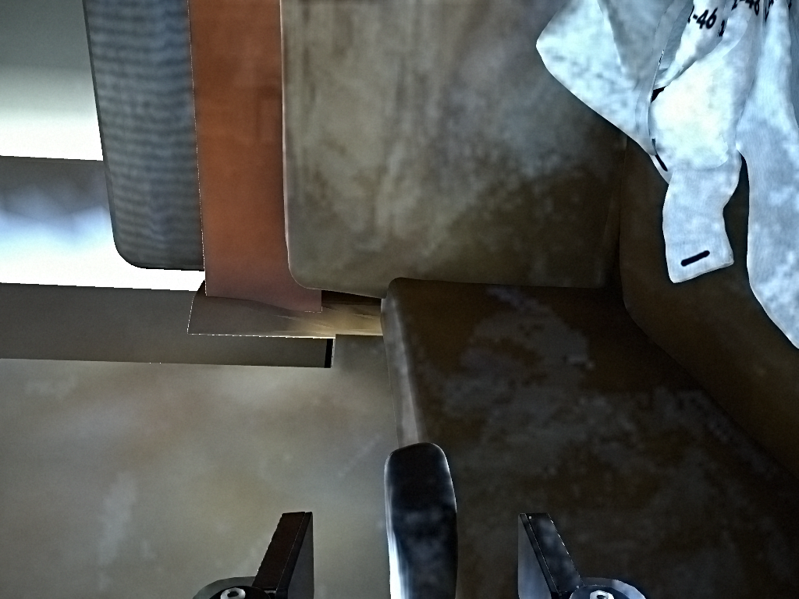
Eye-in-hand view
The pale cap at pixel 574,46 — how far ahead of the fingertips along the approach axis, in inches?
12.7 inches in the pointing direction.
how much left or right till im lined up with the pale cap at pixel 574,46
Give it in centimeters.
12.3 centimeters to the right to line up with the pale cap at pixel 574,46.
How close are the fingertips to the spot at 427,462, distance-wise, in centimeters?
The fingertips are 2.8 centimeters from the spot at 427,462.
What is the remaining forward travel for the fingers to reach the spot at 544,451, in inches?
12.1 inches or so.
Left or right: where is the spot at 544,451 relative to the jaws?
Hmm, right.
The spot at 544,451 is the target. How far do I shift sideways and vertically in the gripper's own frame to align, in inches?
In the gripper's frame, pointing the fingers straight at the spot at 544,451 calls for a shift of 4.1 inches to the right and 3.2 inches down.
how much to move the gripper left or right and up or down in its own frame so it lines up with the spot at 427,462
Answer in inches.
To center the spot at 427,462 on the tool axis, the gripper moves 0.2 inches to the right and 0.5 inches up.
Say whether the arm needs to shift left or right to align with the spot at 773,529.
Looks like right.
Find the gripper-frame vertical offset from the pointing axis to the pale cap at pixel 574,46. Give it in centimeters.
The TCP, moving up or down in the gripper's own frame to center on the pale cap at pixel 574,46, needs to go 21.5 centimeters up.
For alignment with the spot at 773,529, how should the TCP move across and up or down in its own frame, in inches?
To center the spot at 773,529 on the tool axis, the gripper moves 9.0 inches to the right and 4.0 inches down.
